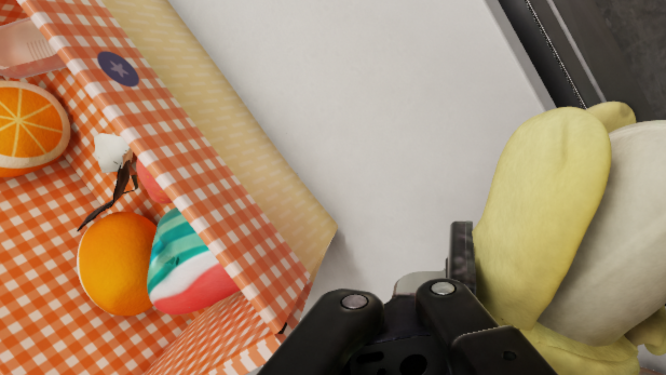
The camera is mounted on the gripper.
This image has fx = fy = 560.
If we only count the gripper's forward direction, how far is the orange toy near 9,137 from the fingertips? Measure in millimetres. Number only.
125
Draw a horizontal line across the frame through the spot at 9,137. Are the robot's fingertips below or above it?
below
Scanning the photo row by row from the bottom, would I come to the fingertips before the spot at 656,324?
no
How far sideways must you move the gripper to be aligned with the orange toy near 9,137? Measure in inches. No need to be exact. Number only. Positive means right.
-11
